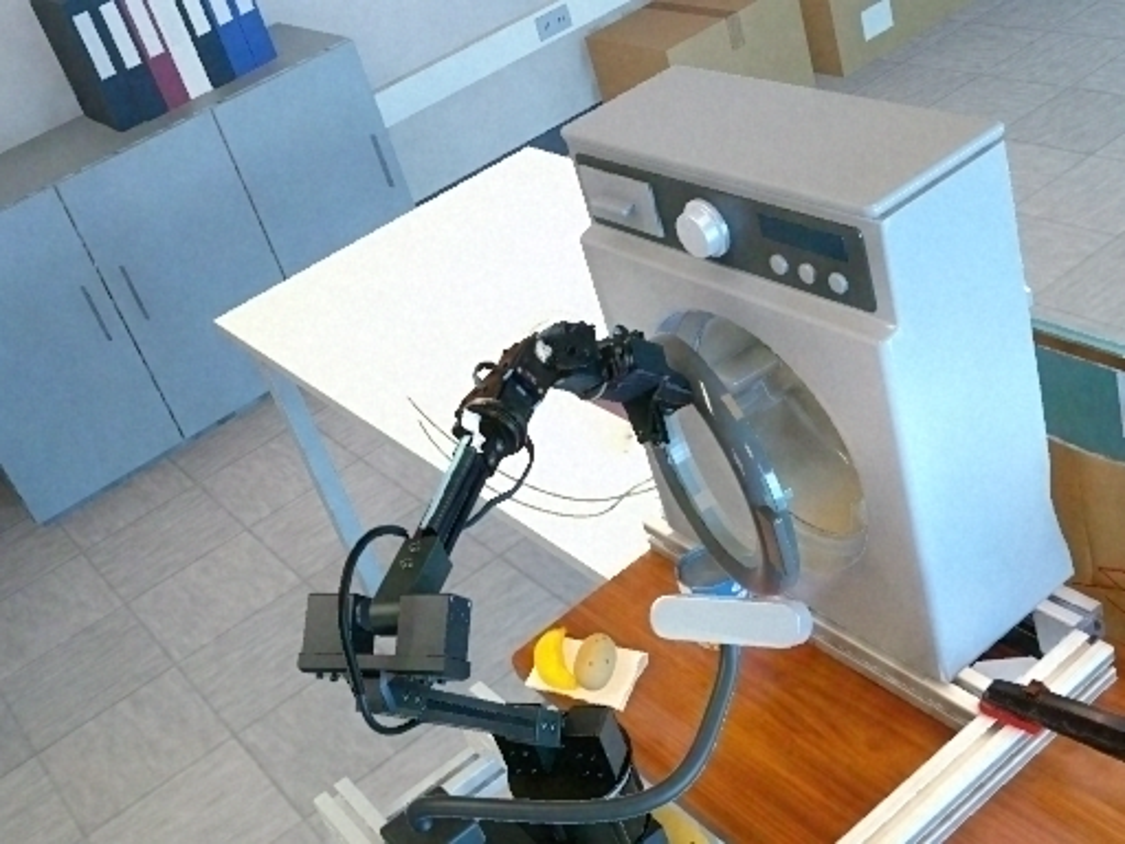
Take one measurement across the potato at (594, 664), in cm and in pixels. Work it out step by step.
Actual size: about 5.5 cm
Opposite edges: (588, 689), (602, 635)
Apparent size = sqrt((602 - 588)^2 + (689 - 635)^2) = 56 px
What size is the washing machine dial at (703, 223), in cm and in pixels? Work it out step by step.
Actual size: about 4.5 cm
Opposite edges: (703, 200), (703, 257)
Apparent size = 257 - 200 = 57 px
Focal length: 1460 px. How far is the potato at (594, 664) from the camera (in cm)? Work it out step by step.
Depth = focal length * actual size / apparent size = 1460 * 5.5 / 56 = 143.4 cm
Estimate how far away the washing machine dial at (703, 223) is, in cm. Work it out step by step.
Depth = focal length * actual size / apparent size = 1460 * 4.5 / 57 = 115.3 cm
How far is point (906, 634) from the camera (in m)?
1.234
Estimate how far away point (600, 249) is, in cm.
131.3
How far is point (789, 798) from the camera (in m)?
1.227
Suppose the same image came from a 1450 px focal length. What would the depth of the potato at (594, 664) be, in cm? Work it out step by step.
Depth = focal length * actual size / apparent size = 1450 * 5.5 / 56 = 142.4 cm
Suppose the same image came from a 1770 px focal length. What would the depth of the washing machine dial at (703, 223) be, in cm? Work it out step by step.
Depth = focal length * actual size / apparent size = 1770 * 4.5 / 57 = 139.7 cm
